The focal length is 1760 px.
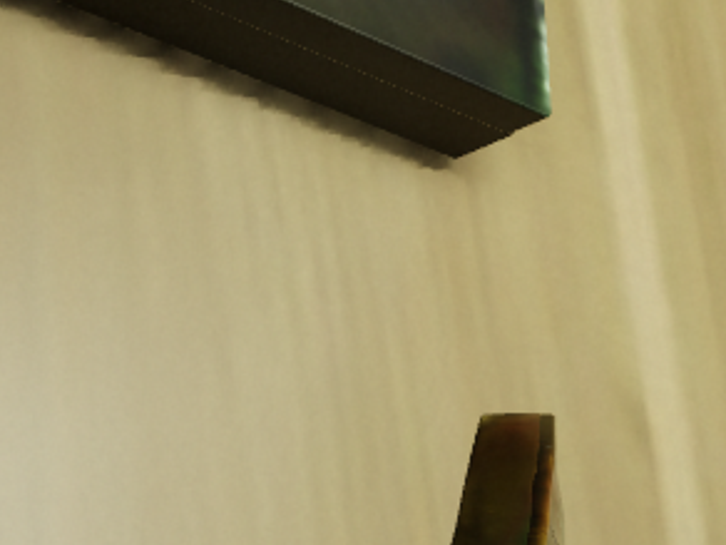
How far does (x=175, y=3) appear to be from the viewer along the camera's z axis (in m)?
0.233

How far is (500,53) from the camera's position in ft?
0.858

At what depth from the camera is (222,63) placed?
249 mm

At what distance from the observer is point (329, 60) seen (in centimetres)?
24.8

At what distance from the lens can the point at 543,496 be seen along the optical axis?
5.66 inches

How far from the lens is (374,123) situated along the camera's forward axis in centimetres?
26.7

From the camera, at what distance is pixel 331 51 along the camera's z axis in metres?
0.245
